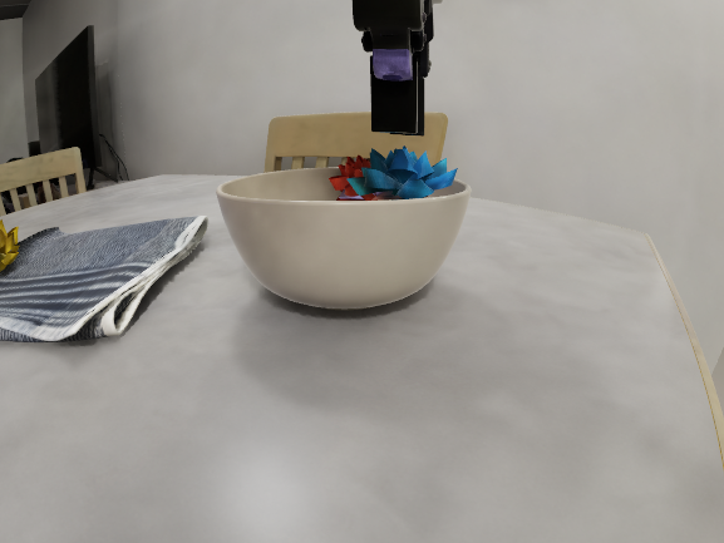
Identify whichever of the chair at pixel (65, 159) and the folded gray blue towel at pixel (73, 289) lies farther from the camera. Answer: chair
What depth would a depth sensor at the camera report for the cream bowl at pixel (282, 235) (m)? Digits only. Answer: 0.181
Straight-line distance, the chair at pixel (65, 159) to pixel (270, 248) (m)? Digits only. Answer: 1.440
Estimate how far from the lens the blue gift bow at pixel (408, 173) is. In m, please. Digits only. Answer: 0.218
